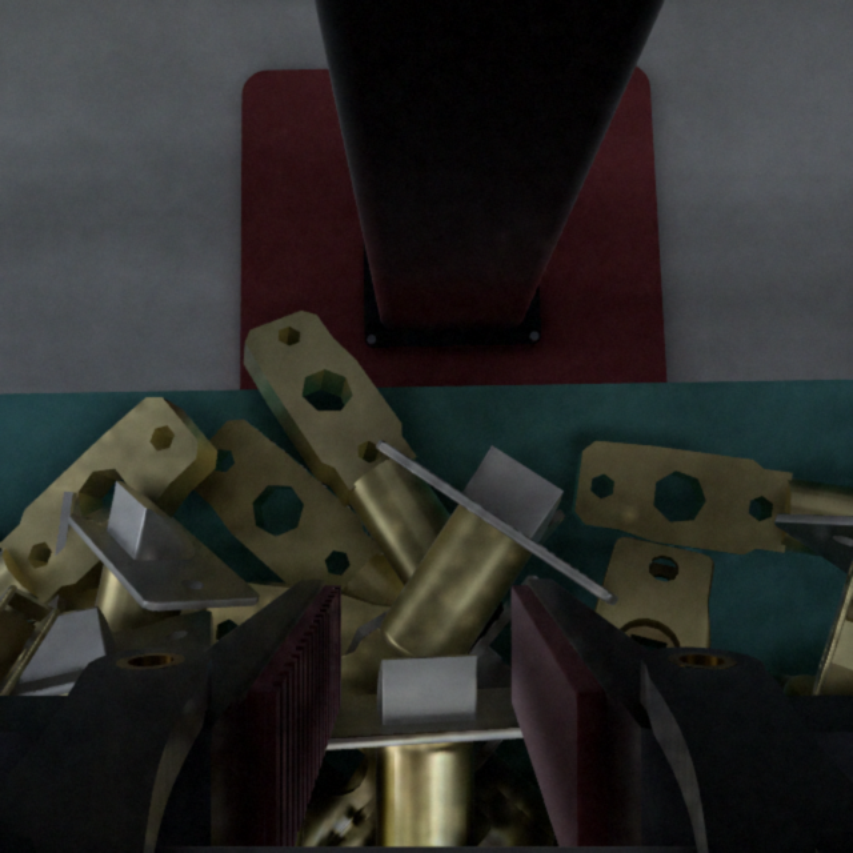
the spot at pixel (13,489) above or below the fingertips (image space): above
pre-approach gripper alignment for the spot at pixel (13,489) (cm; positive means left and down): +11.2, -2.3
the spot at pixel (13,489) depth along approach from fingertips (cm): 8.2
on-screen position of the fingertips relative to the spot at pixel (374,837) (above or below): above
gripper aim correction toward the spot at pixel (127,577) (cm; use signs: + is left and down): +6.2, -0.8
